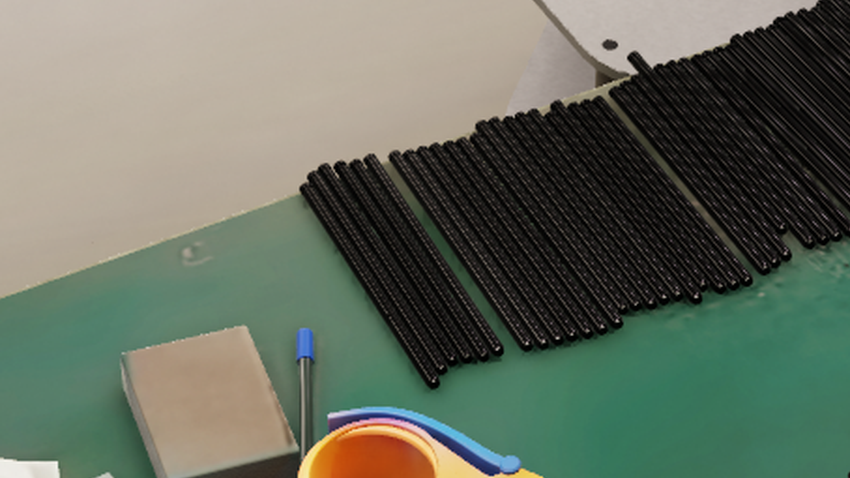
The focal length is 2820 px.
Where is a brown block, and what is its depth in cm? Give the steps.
Pixel: (199, 385)
Edges: (144, 442), (275, 393)
Span in the image = √((275 − 144)² + (442 − 393)²) = 140 px
Physical span ≈ 7.2 cm
Distance = focal length × physical span ÷ span in the image = 2820 × 7.2 ÷ 140 = 145.0 cm
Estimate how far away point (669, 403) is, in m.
1.488
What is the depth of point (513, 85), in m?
2.780
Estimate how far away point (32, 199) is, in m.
2.653
